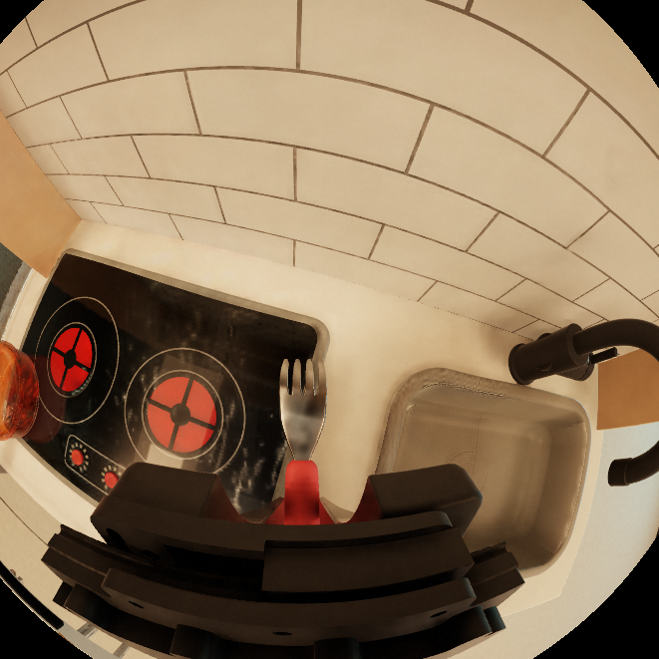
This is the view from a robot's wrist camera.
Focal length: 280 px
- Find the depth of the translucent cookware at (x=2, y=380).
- approximately 11.0 centimetres
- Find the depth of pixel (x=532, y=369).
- approximately 18.3 centimetres
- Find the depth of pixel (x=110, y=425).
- approximately 15.3 centimetres
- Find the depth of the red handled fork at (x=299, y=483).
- approximately 13.8 centimetres
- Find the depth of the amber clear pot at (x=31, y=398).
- approximately 13.2 centimetres
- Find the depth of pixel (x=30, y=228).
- approximately 13.9 centimetres
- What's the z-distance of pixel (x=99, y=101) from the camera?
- approximately 7.7 centimetres
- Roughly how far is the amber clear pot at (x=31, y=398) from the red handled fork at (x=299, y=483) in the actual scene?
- approximately 22.3 centimetres
